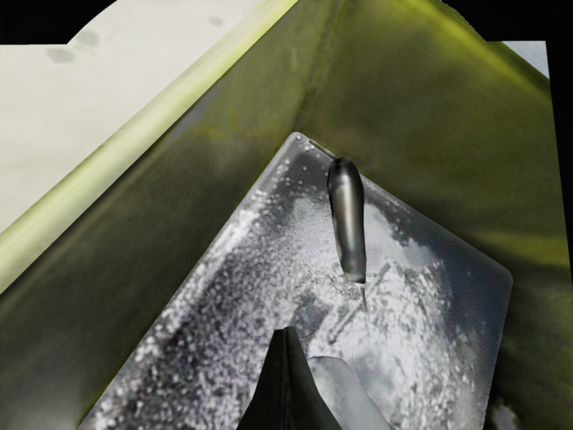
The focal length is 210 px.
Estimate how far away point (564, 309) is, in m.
0.21
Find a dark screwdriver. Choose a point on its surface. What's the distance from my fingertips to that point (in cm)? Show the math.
Where the fingertips would meet: pixel (284, 337), depth: about 9.5 cm
Dark screwdriver: pixel (340, 200), depth: about 22.2 cm
Ahead = object depth - fingertip depth = 22.2 - 9.5 = 12.7 cm
Right of the fingertips: about 5.7 cm
Down from the fingertips: about -6.9 cm
Total distance = sqrt(ahead^2 + right^2 + down^2) = sqrt(12.7^2 + 5.7^2 + (-6.9)^2) = 15.5 cm
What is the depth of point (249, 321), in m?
0.18
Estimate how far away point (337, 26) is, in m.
0.15
